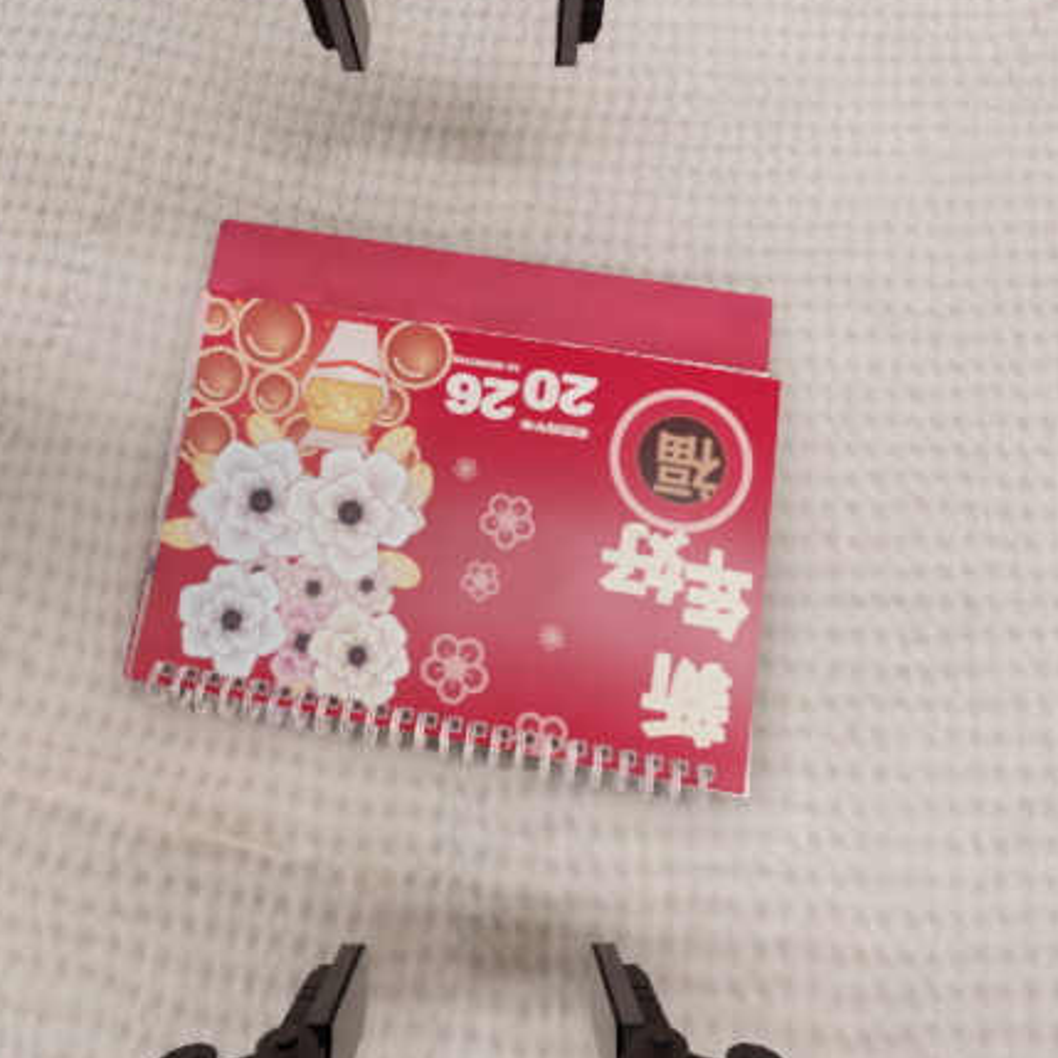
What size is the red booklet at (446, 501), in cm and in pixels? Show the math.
True size ≈ 20.7 cm
Endpoints: (170, 451), (766, 559)
Apparent size = √((766 - 170)² + (559 - 451)²) = 606 px
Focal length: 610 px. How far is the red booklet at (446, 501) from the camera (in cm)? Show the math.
Depth = focal length · true size / apparent size = 610 · 20.7 / 606 = 20.8 cm
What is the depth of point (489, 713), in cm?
19.8
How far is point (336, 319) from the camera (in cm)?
21.8
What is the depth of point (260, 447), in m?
0.21
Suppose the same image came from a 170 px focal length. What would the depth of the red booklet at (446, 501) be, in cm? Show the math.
Depth = focal length · true size / apparent size = 170 · 20.7 / 606 = 5.8 cm
